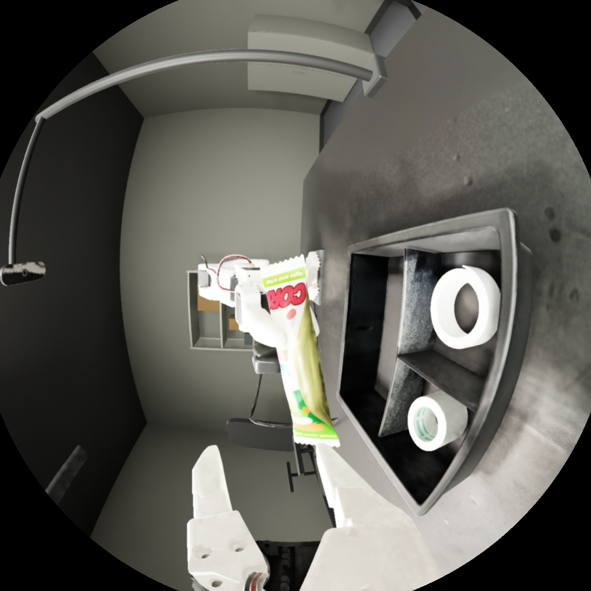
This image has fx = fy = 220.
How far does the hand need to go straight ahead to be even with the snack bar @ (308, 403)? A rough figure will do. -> approx. 4 centimeters
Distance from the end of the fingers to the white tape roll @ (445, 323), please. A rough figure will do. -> approx. 12 centimeters
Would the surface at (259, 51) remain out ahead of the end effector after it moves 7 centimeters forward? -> no
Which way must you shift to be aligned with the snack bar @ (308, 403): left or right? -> right
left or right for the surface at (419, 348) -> right
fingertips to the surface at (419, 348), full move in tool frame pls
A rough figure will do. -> right by 10 centimeters; up by 5 centimeters; forward by 4 centimeters
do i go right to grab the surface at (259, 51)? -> no
